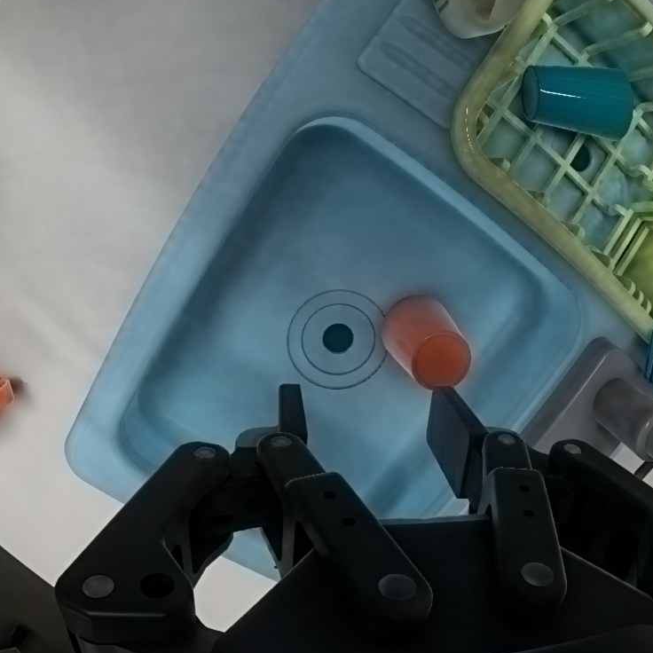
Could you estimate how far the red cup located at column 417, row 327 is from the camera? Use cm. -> 25.1 cm
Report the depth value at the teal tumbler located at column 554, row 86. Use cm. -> 22.6 cm
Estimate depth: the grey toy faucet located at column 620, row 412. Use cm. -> 21.3 cm
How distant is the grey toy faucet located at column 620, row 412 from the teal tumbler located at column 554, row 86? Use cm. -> 16.0 cm
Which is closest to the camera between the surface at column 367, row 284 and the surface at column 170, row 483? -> the surface at column 170, row 483
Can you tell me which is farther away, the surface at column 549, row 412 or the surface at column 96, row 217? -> the surface at column 96, row 217
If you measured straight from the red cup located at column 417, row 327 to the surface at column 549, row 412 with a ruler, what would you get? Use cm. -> 8.1 cm
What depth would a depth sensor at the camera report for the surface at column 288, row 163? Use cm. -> 26.0 cm
